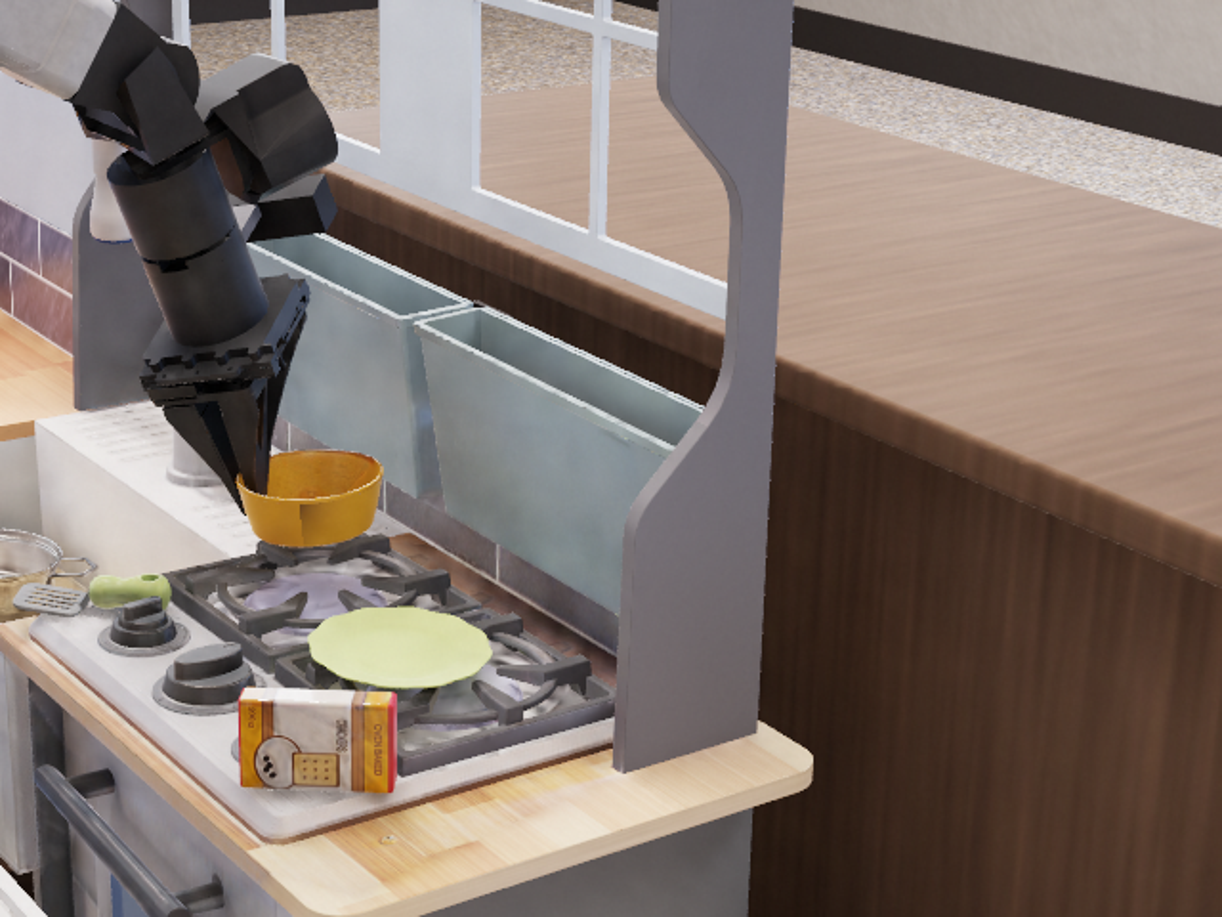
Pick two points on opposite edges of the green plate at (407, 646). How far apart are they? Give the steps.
Physical span ≈ 9.3 cm
Edge pixels: (311, 648), (490, 648)
Span in the image = 490 - 311 = 179 px
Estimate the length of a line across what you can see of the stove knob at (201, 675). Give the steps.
Physical span ≈ 4.5 cm
Edge pixels: (164, 680), (251, 670)
Span in the image = sqrt((251 - 164)^2 + (680 - 670)^2) = 88 px
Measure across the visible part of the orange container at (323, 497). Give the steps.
Physical span ≈ 7.6 cm
Edge pixels: (240, 497), (377, 497)
Span in the image = 377 - 240 = 137 px
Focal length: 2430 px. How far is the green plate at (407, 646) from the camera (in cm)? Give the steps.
Distance from the camera = focal length * physical span / span in the image = 2430 * 9.3 / 179 = 126.3 cm
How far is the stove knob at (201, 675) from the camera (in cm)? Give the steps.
Distance from the camera = focal length * physical span / span in the image = 2430 * 4.5 / 88 = 124.3 cm
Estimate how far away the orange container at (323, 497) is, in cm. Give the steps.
Distance from the camera = focal length * physical span / span in the image = 2430 * 7.6 / 137 = 134.8 cm
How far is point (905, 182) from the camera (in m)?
1.817
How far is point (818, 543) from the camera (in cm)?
142.4
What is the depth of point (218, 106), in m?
1.298
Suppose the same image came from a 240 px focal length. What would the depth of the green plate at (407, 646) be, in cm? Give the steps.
Distance from the camera = focal length * physical span / span in the image = 240 * 9.3 / 179 = 12.5 cm
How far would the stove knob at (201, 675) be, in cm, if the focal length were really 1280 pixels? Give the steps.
Distance from the camera = focal length * physical span / span in the image = 1280 * 4.5 / 88 = 65.5 cm
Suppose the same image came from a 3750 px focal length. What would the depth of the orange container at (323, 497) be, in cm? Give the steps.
Distance from the camera = focal length * physical span / span in the image = 3750 * 7.6 / 137 = 208.0 cm
